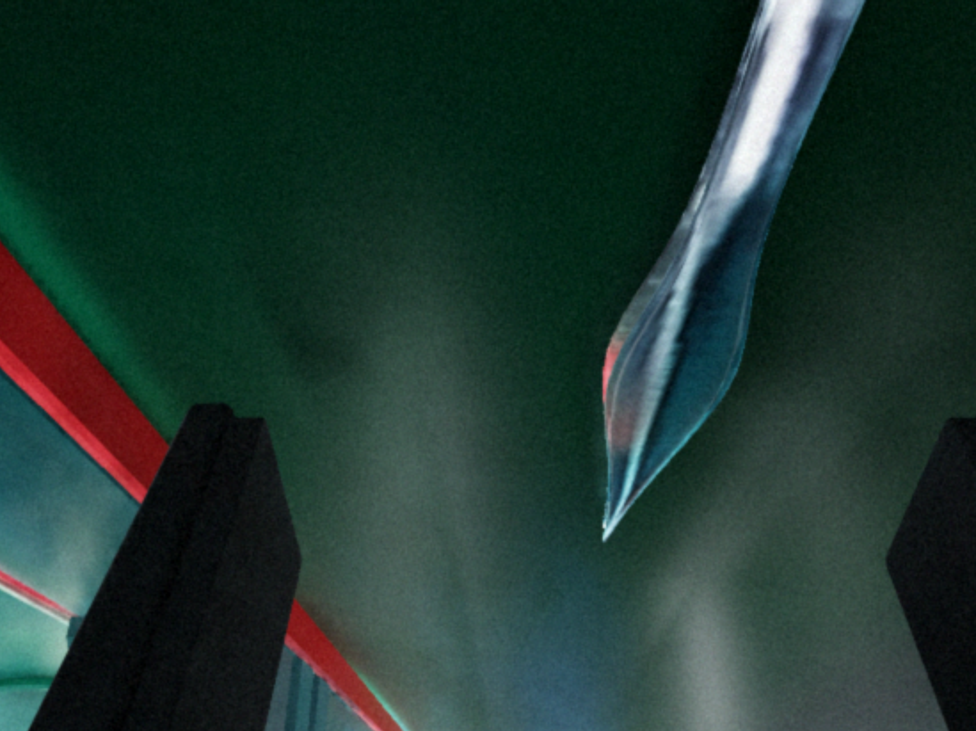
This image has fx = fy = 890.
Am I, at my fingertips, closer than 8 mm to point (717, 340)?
no
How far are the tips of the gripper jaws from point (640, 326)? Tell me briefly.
The gap from the gripper tips to point (640, 326) is around 17 mm.
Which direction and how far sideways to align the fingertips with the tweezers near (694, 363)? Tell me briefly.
Laterally, the tweezers near (694, 363) lies away from the gripper tips by 10 mm right.
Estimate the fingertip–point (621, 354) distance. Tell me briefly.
Right now, point (621, 354) is 15 mm from the gripper tips.
